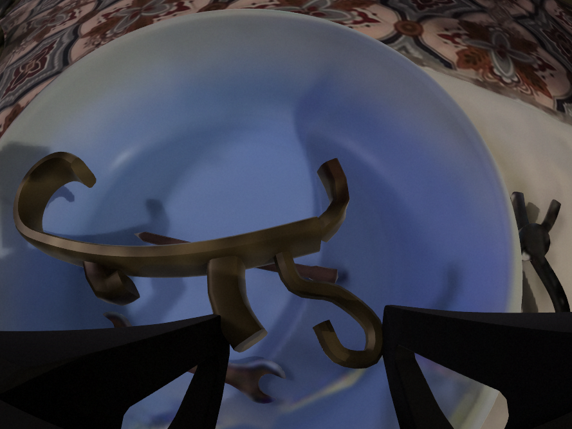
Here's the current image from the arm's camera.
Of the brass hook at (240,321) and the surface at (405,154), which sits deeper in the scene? the surface at (405,154)
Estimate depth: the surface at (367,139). 0.211 m
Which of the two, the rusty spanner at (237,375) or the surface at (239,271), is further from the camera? the rusty spanner at (237,375)
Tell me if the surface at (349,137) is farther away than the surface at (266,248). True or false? true
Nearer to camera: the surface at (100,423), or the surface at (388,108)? the surface at (100,423)
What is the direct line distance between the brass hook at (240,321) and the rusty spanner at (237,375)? 0.107 m
